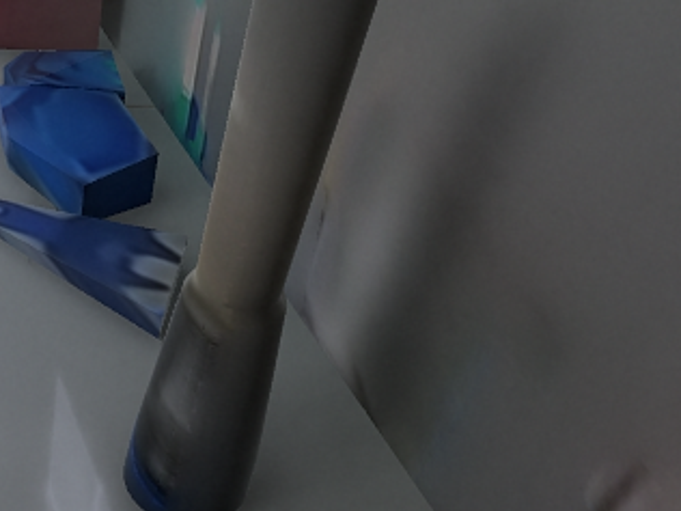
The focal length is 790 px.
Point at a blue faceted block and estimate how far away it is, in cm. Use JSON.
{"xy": [80, 173], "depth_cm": 41.0}
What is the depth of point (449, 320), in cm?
31.0
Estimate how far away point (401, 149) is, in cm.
32.2
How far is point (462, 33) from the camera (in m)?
0.28
